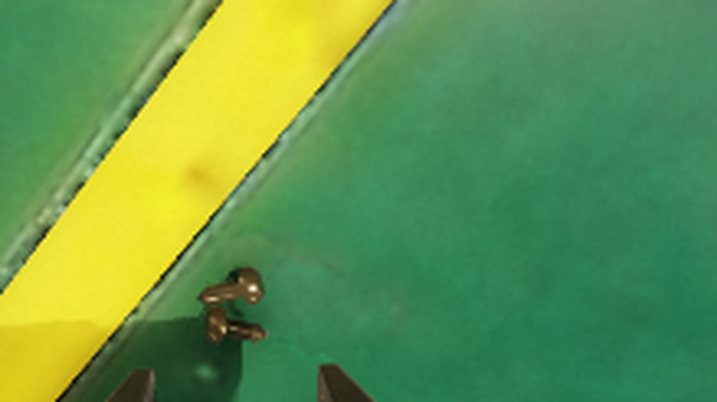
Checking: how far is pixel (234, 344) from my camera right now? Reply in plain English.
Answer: 14.1 cm, roughly.
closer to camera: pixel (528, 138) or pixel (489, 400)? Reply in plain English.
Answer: Closer: pixel (528, 138)
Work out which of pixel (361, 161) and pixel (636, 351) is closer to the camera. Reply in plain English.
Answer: Pixel (361, 161) is closest.
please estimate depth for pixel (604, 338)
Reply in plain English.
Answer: I'd say 15.6 cm.
